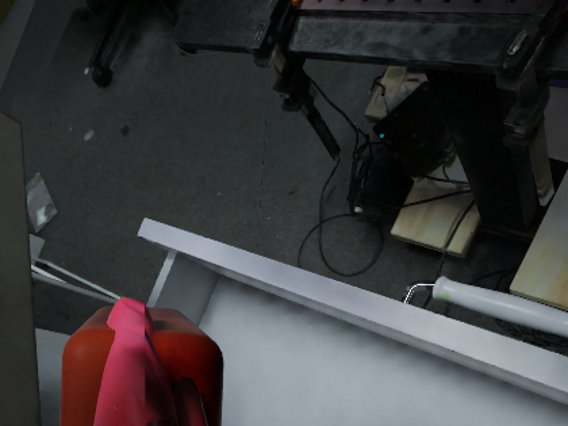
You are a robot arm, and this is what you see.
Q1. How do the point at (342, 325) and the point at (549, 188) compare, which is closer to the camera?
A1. point at (342, 325)

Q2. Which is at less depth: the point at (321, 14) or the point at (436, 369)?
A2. point at (436, 369)

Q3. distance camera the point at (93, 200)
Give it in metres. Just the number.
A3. 1.783

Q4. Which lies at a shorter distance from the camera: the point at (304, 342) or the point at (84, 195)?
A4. point at (304, 342)

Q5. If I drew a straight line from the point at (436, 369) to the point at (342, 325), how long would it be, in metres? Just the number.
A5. 0.085

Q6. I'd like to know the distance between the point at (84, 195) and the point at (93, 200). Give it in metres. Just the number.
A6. 0.059

